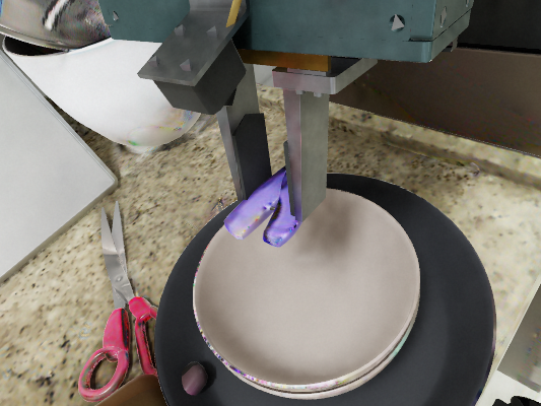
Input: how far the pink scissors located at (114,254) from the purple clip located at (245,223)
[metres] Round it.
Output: about 0.26 meters
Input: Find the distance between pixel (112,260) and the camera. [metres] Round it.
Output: about 0.41 meters
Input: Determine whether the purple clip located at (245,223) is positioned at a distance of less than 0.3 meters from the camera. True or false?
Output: true
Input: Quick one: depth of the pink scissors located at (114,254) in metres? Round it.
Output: about 0.41 meters
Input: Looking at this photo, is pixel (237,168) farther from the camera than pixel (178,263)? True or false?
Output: false
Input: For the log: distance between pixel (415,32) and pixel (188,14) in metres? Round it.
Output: about 0.08 meters
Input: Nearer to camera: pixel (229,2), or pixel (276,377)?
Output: pixel (229,2)
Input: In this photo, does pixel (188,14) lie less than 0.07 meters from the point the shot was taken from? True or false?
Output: false
